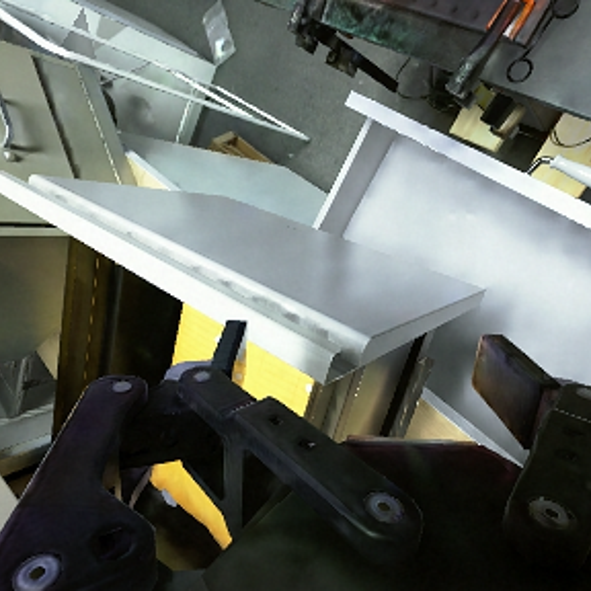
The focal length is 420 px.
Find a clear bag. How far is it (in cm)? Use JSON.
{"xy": [224, 37], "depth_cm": 178.1}
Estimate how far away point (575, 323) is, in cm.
53.8
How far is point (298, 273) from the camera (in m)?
0.301
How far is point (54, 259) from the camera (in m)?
0.716
